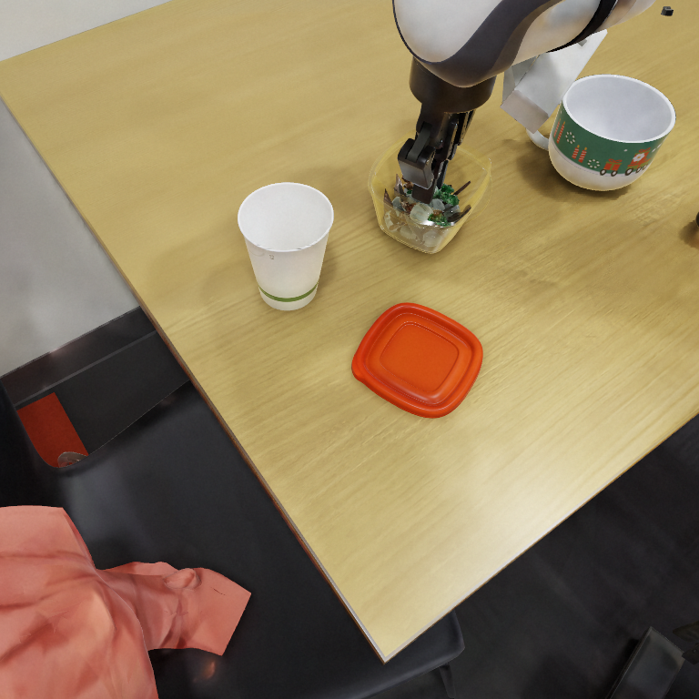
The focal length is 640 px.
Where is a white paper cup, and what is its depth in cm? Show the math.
Pixel: (288, 222)
Opposite edges: (265, 301), (293, 182)
Span in pixels = √((293 - 265)² + (301 - 182)²) = 122 px
True span ≈ 12.3 cm
Depth = focal length × true span / span in pixels = 640 × 12.3 / 122 = 64.5 cm
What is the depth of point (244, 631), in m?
0.75
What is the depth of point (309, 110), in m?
0.84
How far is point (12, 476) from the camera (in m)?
0.70
